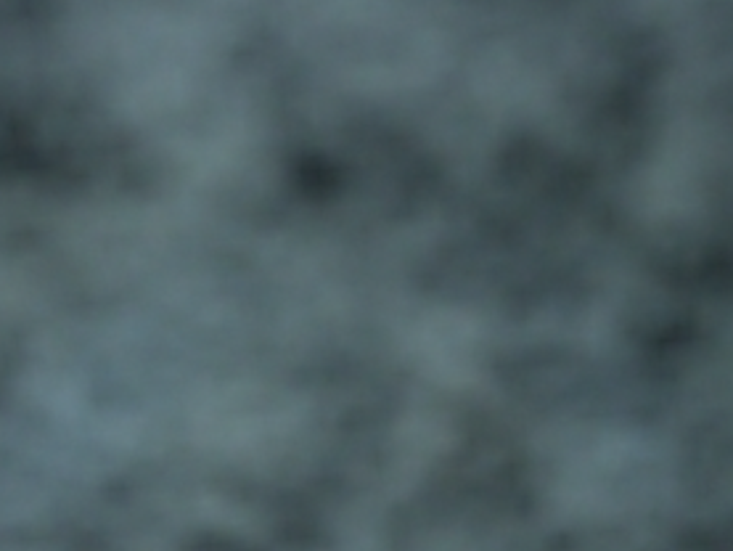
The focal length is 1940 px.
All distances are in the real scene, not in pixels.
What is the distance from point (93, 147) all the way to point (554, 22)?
0.590 feet

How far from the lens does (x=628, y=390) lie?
0.810 meters

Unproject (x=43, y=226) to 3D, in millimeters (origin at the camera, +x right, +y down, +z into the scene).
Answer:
(-125, -19, 748)

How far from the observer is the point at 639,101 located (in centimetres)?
74.4

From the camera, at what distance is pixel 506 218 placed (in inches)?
30.08

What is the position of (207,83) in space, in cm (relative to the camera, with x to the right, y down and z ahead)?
(-6.0, -7.2, 72.4)

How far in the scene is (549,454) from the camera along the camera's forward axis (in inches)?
32.42

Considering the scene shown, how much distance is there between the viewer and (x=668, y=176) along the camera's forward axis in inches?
29.96

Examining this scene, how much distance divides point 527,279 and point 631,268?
42 mm

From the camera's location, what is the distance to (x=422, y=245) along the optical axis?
76.7 cm

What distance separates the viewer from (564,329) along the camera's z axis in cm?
79.3

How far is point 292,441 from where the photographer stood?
80.9 cm

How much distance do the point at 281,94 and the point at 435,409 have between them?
15.9 cm

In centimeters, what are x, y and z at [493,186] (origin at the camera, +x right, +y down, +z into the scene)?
(4.9, -3.5, 75.6)

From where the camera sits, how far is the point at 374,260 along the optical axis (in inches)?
30.25
